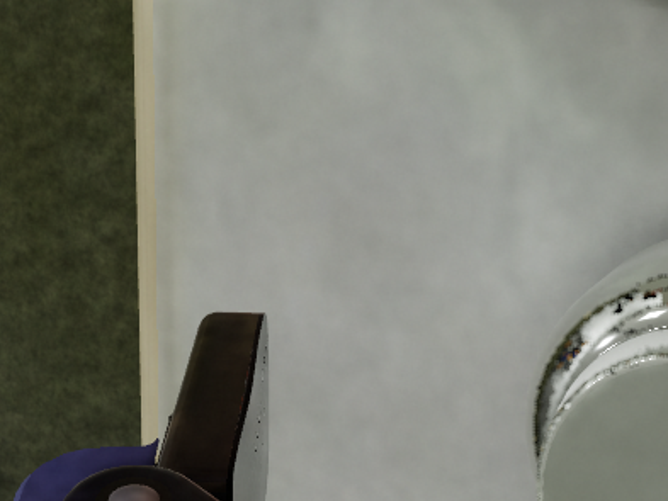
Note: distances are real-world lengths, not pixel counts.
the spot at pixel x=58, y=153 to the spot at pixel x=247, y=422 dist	802 millimeters
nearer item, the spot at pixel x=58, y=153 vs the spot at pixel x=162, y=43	the spot at pixel x=162, y=43
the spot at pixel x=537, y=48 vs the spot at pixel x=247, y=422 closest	the spot at pixel x=247, y=422
